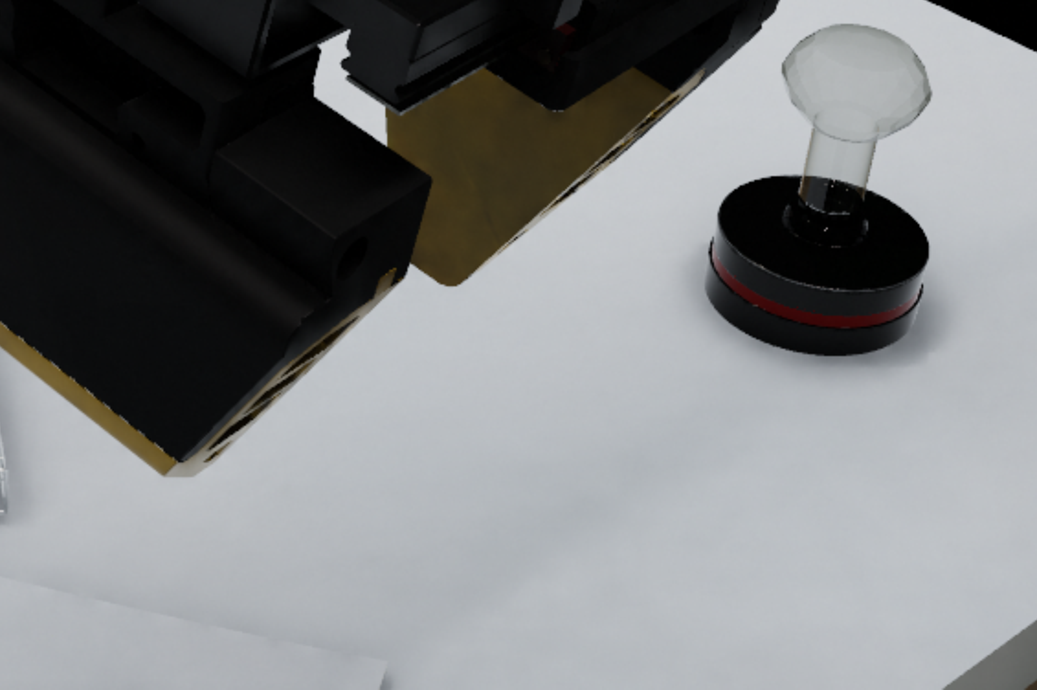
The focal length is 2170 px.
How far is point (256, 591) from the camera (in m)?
0.435
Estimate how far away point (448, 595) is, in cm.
43.9
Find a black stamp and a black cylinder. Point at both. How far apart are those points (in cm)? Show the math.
Black stamp: pixel (775, 233), depth ≈ 52.8 cm
Black cylinder: pixel (870, 336), depth ≈ 52.1 cm
Difference across the image ≈ 3.3 cm
Depth difference = 52.8 - 52.1 = 0.7 cm
Distance = √(difference across the image² + depth difference²) = √(3.3² + 0.7²) = 3.4 cm
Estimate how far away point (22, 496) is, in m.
0.453
